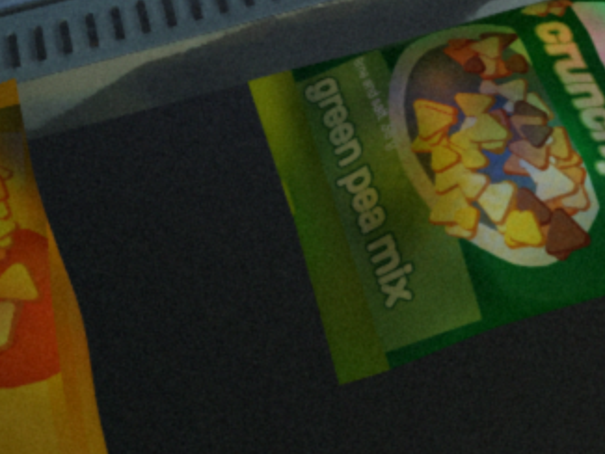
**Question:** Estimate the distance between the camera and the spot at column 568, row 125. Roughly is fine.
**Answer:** About 36 centimeters

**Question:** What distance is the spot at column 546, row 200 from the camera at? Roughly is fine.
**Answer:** About 35 centimeters

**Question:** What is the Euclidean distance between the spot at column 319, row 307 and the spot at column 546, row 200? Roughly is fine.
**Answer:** About 8 centimeters

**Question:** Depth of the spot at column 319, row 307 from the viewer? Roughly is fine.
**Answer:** About 36 centimeters

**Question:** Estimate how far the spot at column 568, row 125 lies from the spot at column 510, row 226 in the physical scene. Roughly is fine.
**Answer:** About 4 centimeters

